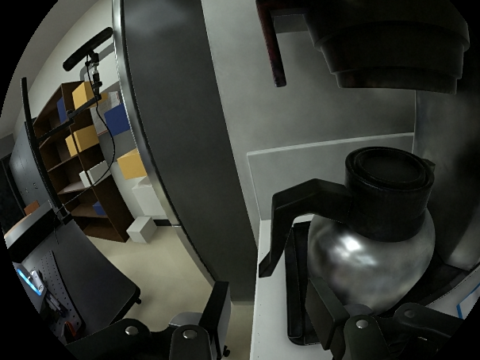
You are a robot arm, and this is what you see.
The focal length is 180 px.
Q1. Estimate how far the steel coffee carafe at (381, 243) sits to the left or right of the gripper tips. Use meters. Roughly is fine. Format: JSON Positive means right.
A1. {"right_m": 0.10}

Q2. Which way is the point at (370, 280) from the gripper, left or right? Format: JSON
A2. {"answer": "right"}

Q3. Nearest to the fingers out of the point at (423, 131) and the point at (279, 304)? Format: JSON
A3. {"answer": "point at (279, 304)"}

